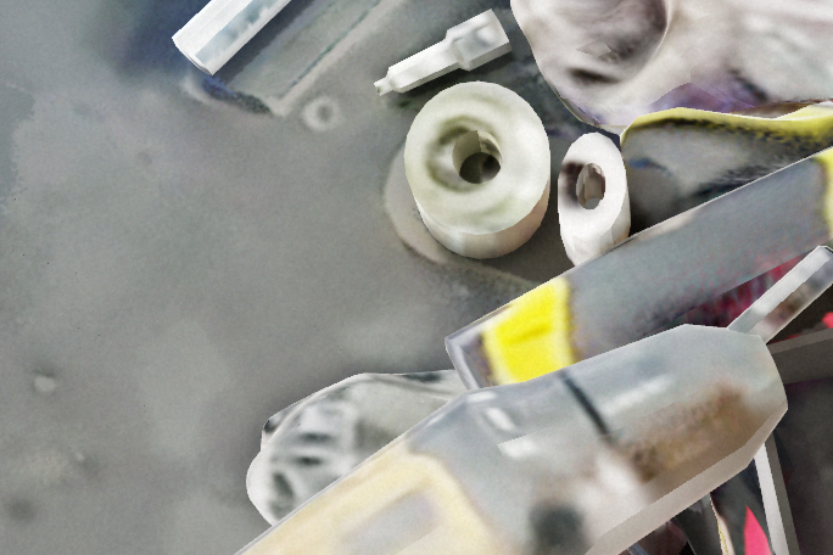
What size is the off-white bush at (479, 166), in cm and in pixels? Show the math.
True size ≈ 5.8 cm
Edges: (450, 87), (512, 251)
Size in pixels = √((512 − 450)² + (251 − 87)²) = 175 px
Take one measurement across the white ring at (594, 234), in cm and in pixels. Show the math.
True size ≈ 2.2 cm
Edges: (557, 202), (628, 194)
Size in pixels = √((628 − 557)² + (202 − 194)²) = 71 px
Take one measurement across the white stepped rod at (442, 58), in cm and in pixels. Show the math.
True size ≈ 4.7 cm
Edges: (377, 91), (502, 28)
Size in pixels = √((502 − 377)² + (91 − 28)²) = 140 px
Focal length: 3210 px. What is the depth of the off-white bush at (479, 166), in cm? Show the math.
Depth = focal length × true size / size in pixels = 3210 × 5.8 / 175 = 106.4 cm
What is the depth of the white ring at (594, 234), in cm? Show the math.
Depth = focal length × true size / size in pixels = 3210 × 2.2 / 71 = 99.5 cm
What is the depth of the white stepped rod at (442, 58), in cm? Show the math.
Depth = focal length × true size / size in pixels = 3210 × 4.7 / 140 = 107.8 cm
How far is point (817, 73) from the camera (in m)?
1.061
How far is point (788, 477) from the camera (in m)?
0.921
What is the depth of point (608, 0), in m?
1.069
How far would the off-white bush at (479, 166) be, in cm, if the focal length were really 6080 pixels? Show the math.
Depth = focal length × true size / size in pixels = 6080 × 5.8 / 175 = 201.5 cm
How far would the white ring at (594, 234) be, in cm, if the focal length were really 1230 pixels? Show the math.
Depth = focal length × true size / size in pixels = 1230 × 2.2 / 71 = 38.1 cm
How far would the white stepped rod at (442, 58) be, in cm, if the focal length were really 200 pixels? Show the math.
Depth = focal length × true size / size in pixels = 200 × 4.7 / 140 = 6.7 cm
